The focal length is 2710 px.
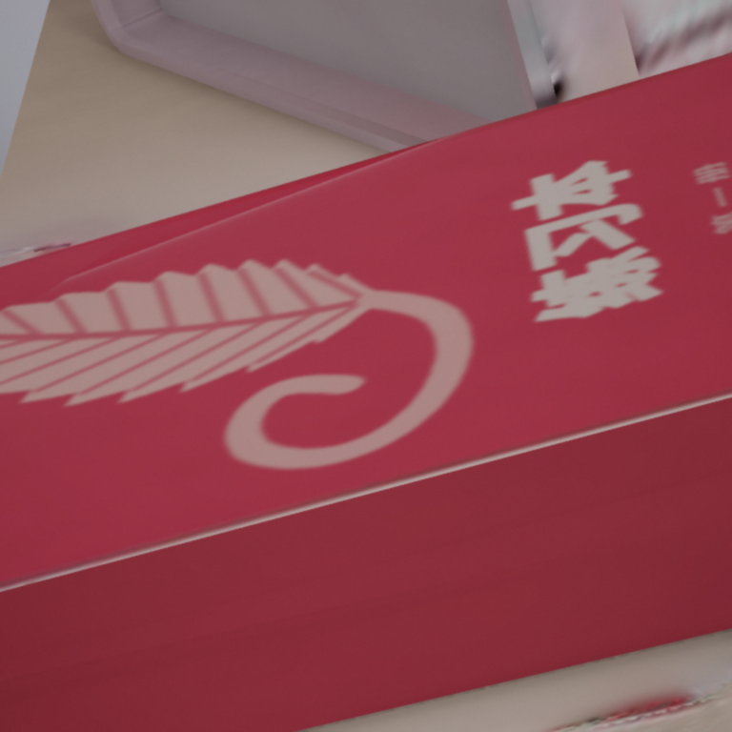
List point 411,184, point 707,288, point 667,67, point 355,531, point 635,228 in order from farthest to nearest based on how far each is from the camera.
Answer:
point 667,67 → point 411,184 → point 635,228 → point 707,288 → point 355,531

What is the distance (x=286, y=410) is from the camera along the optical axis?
631 millimetres

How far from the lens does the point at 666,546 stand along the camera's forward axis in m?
0.587

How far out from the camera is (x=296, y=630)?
59.8cm

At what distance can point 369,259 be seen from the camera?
69.8cm

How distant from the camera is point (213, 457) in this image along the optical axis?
61.9 cm

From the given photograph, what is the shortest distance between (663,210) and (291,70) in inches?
14.11

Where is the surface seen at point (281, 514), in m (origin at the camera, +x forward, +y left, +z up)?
(0.583, 0.018, -0.032)

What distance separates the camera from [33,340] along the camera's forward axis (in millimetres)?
719

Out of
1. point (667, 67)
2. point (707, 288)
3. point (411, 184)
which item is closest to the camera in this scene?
point (707, 288)

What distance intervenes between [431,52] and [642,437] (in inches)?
13.93

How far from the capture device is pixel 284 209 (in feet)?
2.462

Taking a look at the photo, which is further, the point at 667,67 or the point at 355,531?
the point at 667,67

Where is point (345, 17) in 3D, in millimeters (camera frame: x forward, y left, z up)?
(952, 7, 122)

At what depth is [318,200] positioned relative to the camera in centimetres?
74.8

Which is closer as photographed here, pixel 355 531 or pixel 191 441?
pixel 355 531

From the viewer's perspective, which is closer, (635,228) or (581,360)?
(581,360)

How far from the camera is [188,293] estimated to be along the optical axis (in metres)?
0.716

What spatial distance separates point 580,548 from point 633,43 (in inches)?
11.56

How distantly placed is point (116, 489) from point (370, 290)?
0.318 feet

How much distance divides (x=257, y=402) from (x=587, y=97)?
169mm

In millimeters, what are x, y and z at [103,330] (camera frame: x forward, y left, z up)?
(710, 69, 9)

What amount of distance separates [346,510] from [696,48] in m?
0.321
